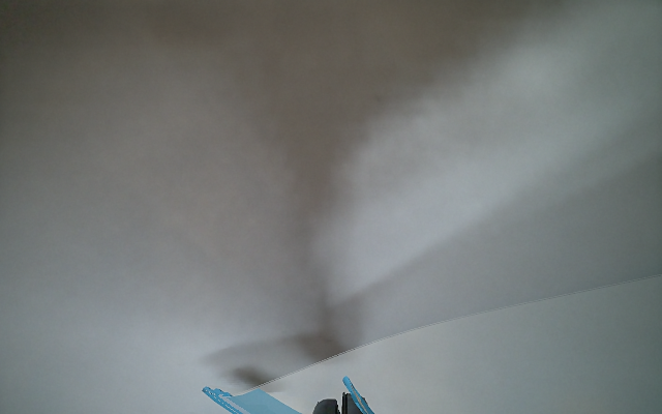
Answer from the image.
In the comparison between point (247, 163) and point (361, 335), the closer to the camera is point (247, 163).
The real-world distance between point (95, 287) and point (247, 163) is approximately 4.5 cm.
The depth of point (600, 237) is 6.2 cm.
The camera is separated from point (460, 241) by 6.4 cm.
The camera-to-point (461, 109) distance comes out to 4.6 cm.
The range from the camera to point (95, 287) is 7.7 cm.
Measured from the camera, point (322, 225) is 6.2 cm away.
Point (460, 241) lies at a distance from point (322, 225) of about 2.2 cm.
